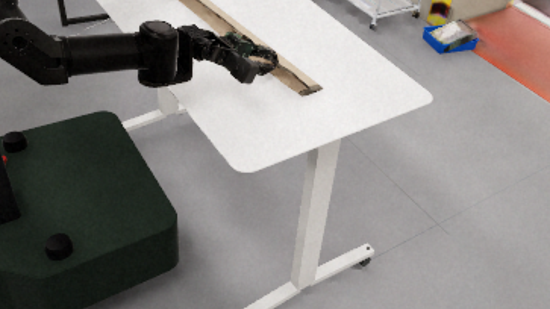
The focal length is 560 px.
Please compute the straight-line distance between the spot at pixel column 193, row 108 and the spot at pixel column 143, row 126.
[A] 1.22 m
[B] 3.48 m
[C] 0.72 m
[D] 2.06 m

[A] 1.22 m

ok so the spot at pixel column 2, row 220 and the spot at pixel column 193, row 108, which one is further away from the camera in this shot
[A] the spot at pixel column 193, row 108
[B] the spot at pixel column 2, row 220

[B] the spot at pixel column 2, row 220

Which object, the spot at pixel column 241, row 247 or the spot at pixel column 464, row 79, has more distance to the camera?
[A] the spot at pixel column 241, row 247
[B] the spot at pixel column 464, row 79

[B] the spot at pixel column 464, row 79

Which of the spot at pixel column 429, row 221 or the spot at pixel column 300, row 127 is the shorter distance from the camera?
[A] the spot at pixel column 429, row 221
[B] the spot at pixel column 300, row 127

[B] the spot at pixel column 300, row 127

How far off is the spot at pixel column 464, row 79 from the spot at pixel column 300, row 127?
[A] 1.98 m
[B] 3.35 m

[A] 1.98 m

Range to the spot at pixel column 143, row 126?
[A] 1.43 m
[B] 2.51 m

[B] 2.51 m

